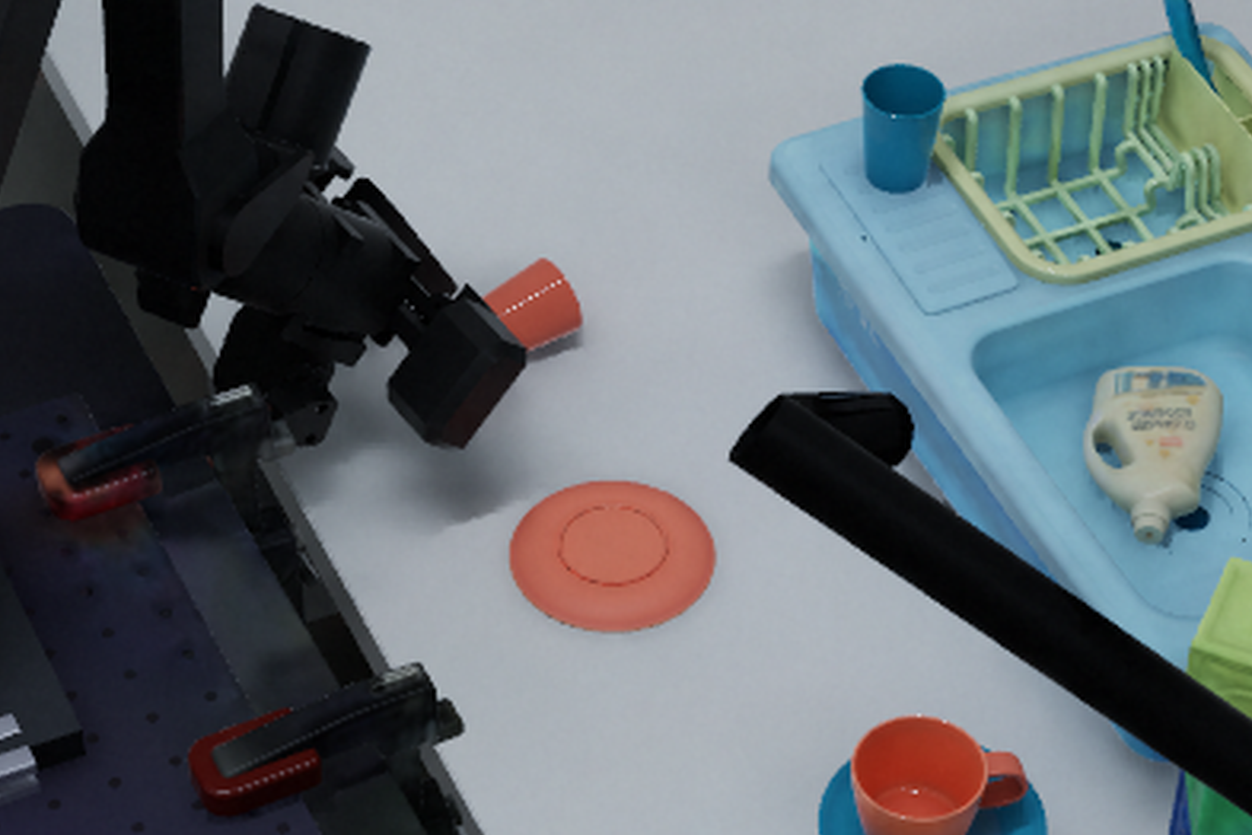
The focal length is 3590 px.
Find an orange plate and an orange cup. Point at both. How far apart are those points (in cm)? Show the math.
Orange plate: pixel (555, 549), depth ≈ 169.8 cm
Orange cup: pixel (912, 801), depth ≈ 155.1 cm
Difference across the image ≈ 19.4 cm
Depth difference = 169.8 − 155.1 = 14.7 cm
Distance = √(difference across the image² + depth difference²) = √(19.4² + 14.7²) = 24.3 cm
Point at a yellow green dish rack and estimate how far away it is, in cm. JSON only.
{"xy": [1247, 141], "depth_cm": 179.6}
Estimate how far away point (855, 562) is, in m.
1.714
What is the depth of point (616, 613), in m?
1.674
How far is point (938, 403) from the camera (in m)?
1.664
